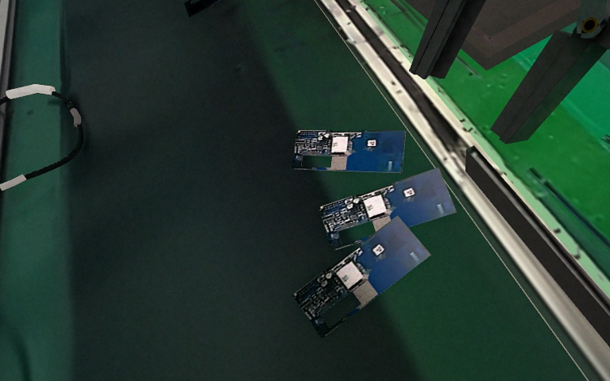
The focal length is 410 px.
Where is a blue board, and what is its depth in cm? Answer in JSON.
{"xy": [422, 205], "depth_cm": 30.8}
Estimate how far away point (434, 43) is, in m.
0.240
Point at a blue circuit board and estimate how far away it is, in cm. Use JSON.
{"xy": [368, 275], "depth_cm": 29.4}
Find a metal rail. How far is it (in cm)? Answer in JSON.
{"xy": [565, 313], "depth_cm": 24.9}
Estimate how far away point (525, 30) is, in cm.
34.4
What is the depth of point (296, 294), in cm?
29.8
